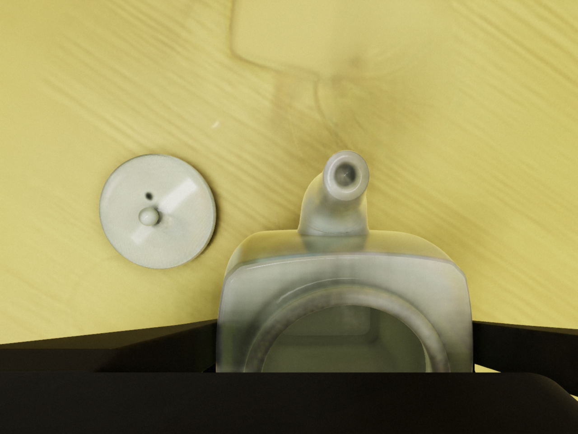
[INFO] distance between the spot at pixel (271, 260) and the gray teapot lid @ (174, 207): 102 millimetres.
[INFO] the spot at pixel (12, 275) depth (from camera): 202 millimetres.
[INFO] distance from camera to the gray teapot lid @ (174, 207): 178 millimetres.
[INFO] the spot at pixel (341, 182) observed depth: 90 millimetres.
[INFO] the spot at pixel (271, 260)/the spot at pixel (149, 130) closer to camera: The spot at pixel (271, 260).
